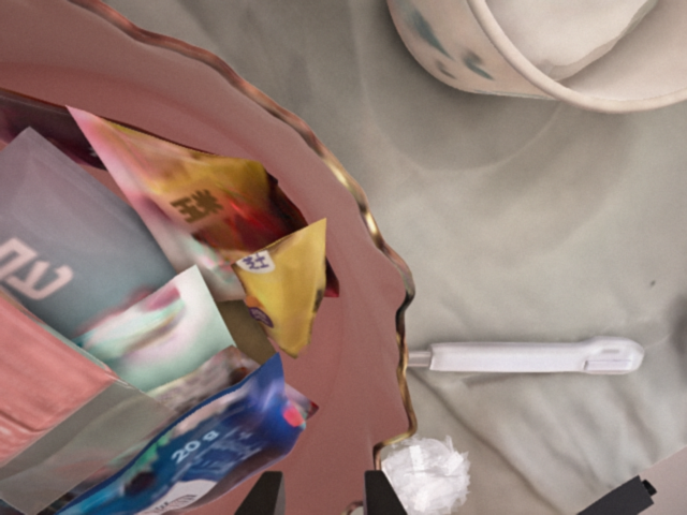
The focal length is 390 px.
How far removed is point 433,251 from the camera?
0.193 meters

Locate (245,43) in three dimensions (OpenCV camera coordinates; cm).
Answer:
(-3.7, -8.1, 14.9)

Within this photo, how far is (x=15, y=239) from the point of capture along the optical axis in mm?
109

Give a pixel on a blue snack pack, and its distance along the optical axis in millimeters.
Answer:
[222, 449], 146 millimeters

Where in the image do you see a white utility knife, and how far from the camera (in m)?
[479, 353], 0.206 m

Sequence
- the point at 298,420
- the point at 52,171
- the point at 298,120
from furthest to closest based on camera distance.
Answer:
the point at 298,420, the point at 52,171, the point at 298,120

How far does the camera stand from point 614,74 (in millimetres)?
132

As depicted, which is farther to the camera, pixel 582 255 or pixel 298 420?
pixel 582 255

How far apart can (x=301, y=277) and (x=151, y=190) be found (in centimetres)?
5.7

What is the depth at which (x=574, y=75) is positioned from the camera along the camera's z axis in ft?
0.486

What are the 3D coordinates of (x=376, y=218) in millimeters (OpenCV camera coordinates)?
(15, -18, 184)

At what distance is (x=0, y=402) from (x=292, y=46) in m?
0.151

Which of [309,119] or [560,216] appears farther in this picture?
[560,216]

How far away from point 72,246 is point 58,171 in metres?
0.024

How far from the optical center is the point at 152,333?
0.431 ft

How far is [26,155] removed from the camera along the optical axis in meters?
0.115

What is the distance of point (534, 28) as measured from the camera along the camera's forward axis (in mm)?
116

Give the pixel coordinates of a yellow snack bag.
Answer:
(288, 294)

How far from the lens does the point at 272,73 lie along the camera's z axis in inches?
6.07

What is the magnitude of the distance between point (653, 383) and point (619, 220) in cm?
11.9
